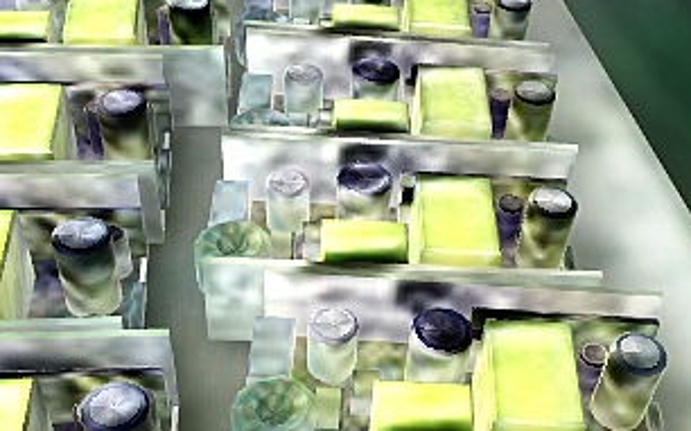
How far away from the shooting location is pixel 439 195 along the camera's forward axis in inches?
10.06

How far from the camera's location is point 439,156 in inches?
10.81

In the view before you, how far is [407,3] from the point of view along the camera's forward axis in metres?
0.328

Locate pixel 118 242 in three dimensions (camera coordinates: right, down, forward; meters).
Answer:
(-0.057, 0.007, 0.254)

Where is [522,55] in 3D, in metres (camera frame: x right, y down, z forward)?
(0.058, -0.053, 0.312)

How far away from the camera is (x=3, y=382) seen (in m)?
0.206

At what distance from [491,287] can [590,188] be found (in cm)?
9.0

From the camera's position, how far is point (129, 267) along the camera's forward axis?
0.859 feet

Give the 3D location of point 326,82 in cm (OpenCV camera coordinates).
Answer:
(-0.6, -4.4, 32.1)

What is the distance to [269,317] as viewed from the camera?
0.241 m

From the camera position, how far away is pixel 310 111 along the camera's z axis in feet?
1.024

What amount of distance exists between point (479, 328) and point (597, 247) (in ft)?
0.222

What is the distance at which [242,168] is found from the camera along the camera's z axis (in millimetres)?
279

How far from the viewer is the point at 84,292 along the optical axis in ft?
0.802
